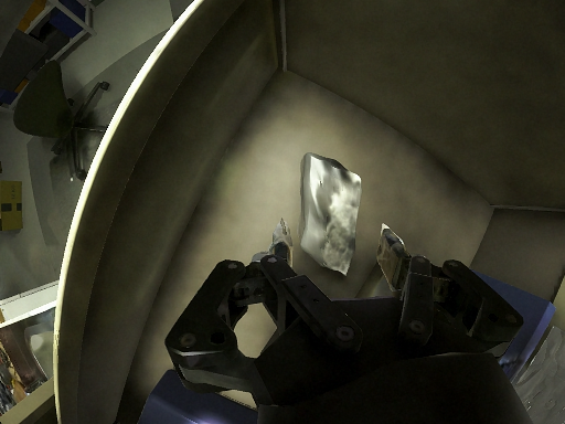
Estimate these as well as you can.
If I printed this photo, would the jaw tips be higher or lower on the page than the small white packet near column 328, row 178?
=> lower
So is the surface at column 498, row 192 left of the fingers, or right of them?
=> right
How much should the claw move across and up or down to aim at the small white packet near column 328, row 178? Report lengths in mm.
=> 3 millimetres to the left, then 40 millimetres up
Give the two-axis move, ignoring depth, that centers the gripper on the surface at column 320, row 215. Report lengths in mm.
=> 9 millimetres to the left, then 14 millimetres up
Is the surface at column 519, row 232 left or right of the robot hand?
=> right
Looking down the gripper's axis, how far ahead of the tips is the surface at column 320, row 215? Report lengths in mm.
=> 14 millimetres
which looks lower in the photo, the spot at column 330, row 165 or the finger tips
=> the finger tips
